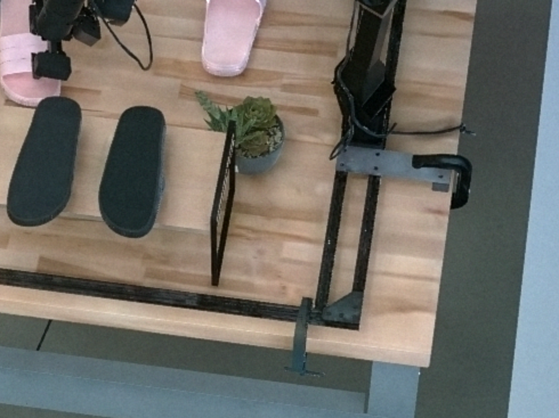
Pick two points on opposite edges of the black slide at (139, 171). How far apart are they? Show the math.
Real span ≈ 9.5 cm
Opposite edges: (105, 163), (164, 178)
Apparent span = √((164 − 105)² + (178 − 163)²) = 61 px
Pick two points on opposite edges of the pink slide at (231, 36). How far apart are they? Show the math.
Real span ≈ 8.4 cm
Opposite edges: (204, 34), (254, 39)
Apparent span = √((254 − 204)² + (39 − 34)²) = 50 px
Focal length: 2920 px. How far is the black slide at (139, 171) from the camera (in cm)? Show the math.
Depth = focal length × real span ÷ apparent span = 2920 × 9.5 ÷ 61 = 454.8 cm
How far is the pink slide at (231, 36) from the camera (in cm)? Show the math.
Depth = focal length × real span ÷ apparent span = 2920 × 8.4 ÷ 50 = 490.6 cm
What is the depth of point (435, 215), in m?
4.710
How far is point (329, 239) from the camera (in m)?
4.658
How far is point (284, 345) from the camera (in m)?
4.595
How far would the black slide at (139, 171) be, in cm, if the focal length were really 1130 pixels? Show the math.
Depth = focal length × real span ÷ apparent span = 1130 × 9.5 ÷ 61 = 176.0 cm
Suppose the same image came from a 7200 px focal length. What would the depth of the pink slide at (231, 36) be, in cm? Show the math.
Depth = focal length × real span ÷ apparent span = 7200 × 8.4 ÷ 50 = 1209.6 cm
